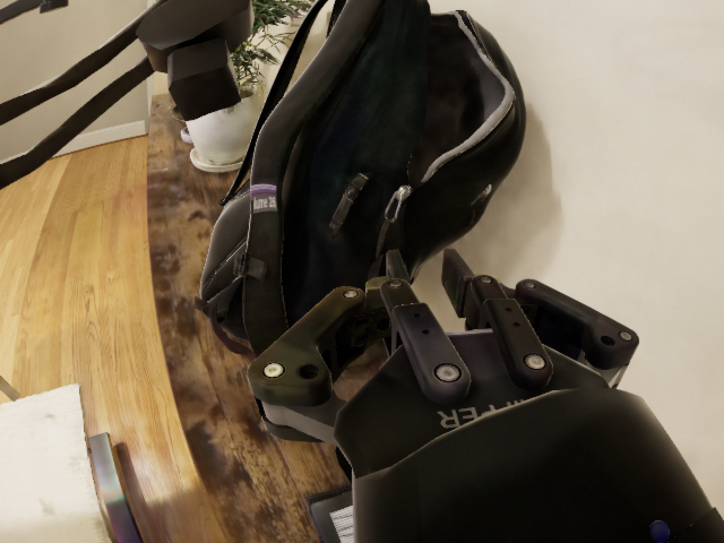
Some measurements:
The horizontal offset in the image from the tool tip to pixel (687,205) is 0.23m to the right.
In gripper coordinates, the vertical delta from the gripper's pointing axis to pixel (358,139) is 0.06m up.
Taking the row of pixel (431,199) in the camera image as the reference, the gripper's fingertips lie below it.
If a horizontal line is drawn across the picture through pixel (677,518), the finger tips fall above it.
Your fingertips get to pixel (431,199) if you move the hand 0.02m to the right, 0.02m up and 0.09m forward.
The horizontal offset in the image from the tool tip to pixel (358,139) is 0.03m to the left.
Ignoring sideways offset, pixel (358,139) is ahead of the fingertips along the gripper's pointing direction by 0.11m.
